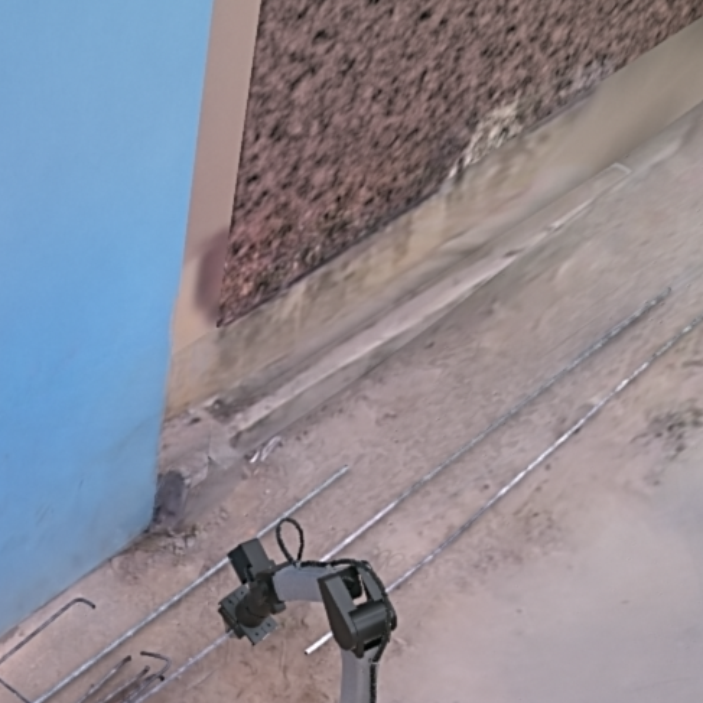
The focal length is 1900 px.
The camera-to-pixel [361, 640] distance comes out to 9.9ft.
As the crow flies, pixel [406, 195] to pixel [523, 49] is 1.4ft.
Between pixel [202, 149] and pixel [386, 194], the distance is 2.4ft.
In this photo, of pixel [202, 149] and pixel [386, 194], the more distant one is pixel [386, 194].
